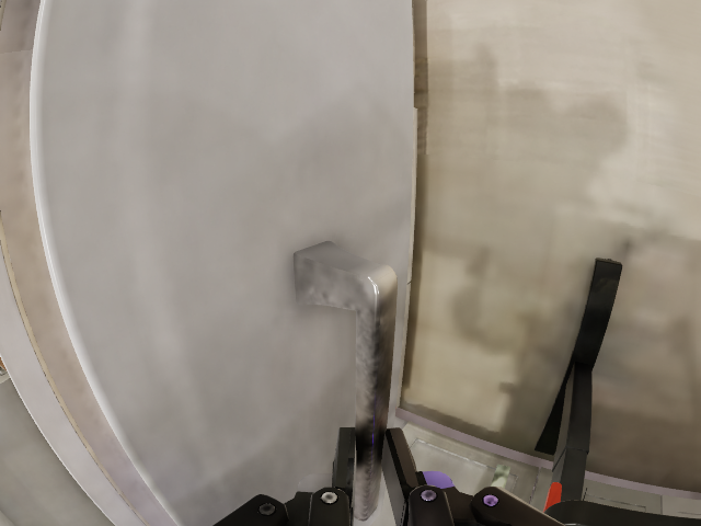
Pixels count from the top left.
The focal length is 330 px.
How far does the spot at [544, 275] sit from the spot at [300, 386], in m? 0.819
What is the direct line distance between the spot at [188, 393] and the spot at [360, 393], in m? 0.057
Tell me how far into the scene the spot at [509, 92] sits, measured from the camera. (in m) 0.678
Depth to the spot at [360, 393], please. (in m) 0.109
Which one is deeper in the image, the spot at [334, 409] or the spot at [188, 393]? spot at [334, 409]
